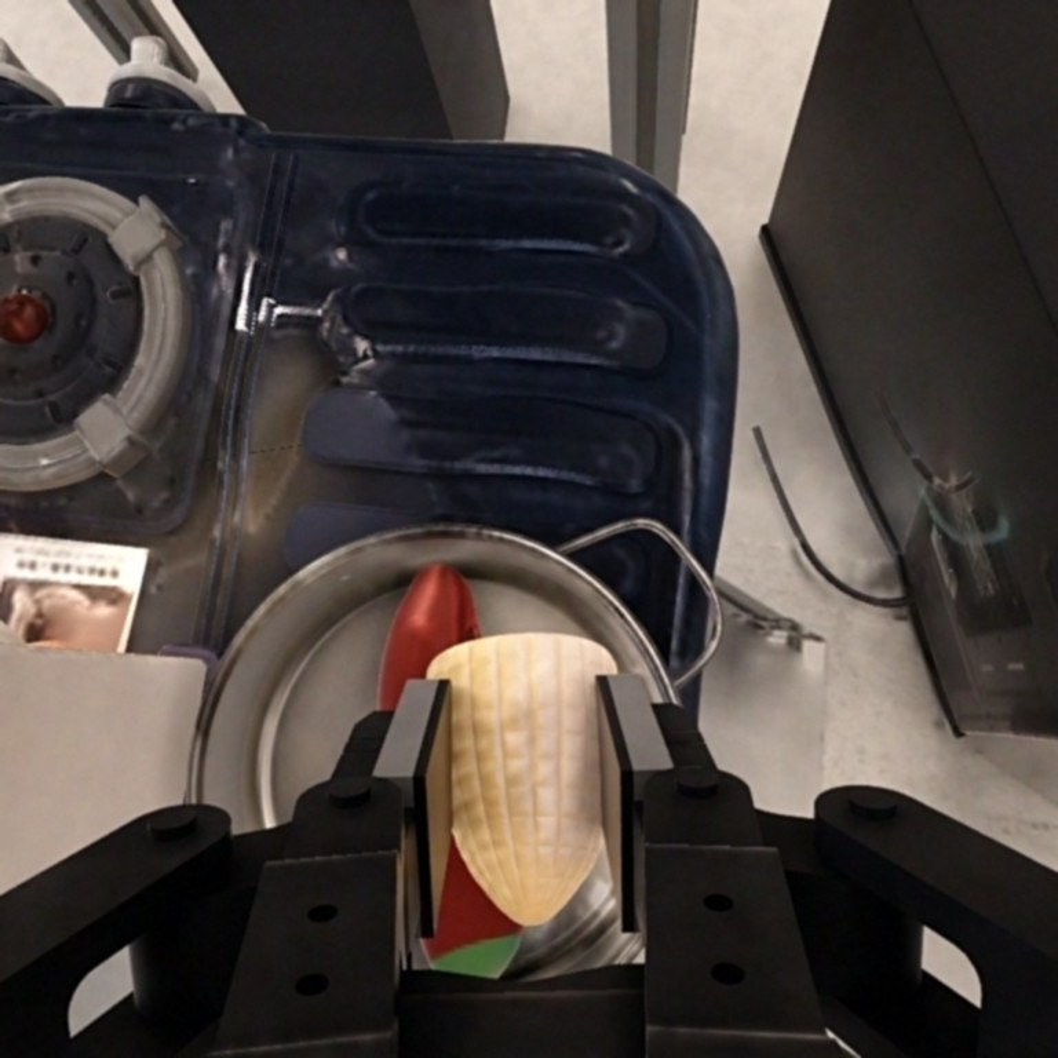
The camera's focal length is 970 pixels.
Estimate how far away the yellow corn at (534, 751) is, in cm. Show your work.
Physical size ~ 4.2 cm
Edges: (515, 633), (560, 909)
Apparent size = sqrt((560 - 515)**2 + (909 - 633)**2) = 280 px
Depth = focal length * physical size / apparent size = 970 * 4.2 / 280 = 14.6 cm
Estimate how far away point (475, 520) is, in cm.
22.8
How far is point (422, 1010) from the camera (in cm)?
7.7
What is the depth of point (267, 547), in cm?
23.5
